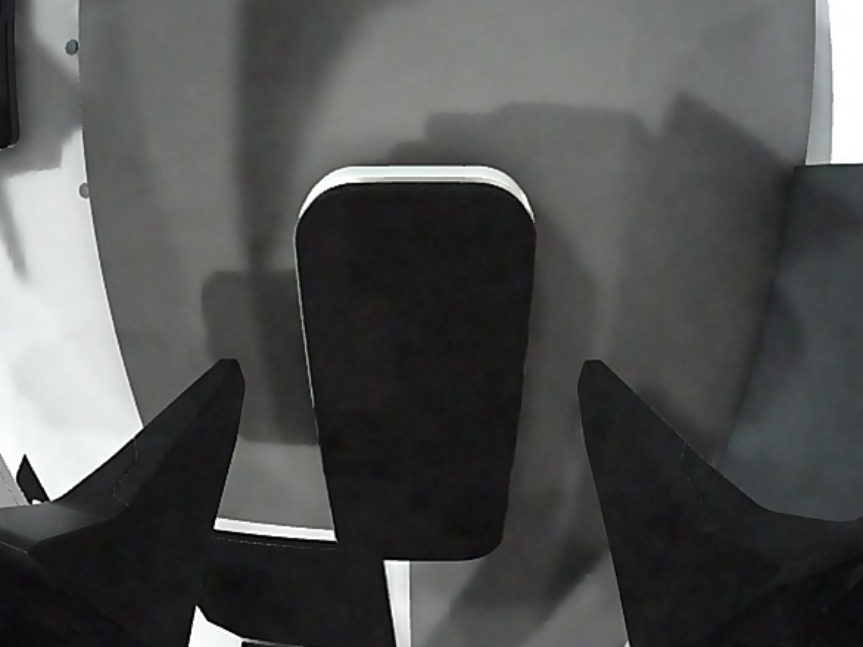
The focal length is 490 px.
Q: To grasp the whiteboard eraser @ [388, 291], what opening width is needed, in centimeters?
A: around 5.6 cm
